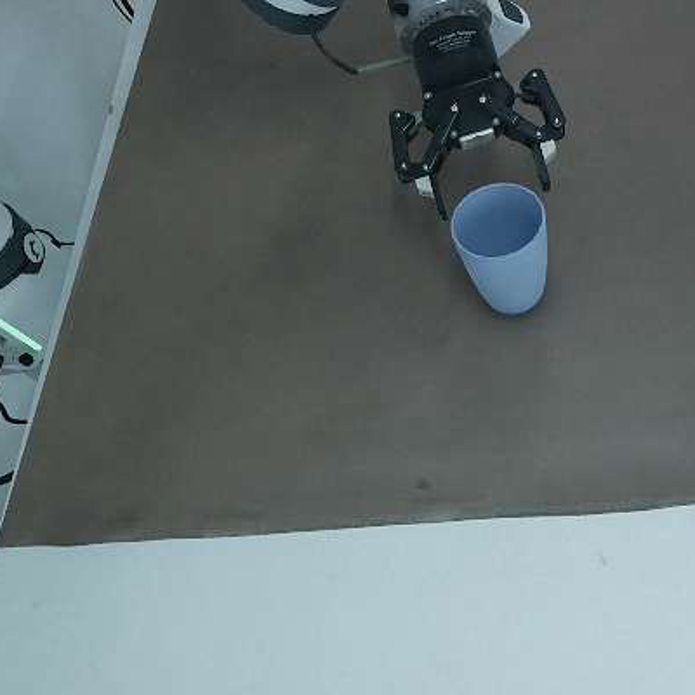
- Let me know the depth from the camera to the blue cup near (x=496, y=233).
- Estimated at 0.686 m.
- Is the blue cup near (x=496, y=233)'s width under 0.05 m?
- No
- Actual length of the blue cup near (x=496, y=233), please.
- Roughly 0.114 m.
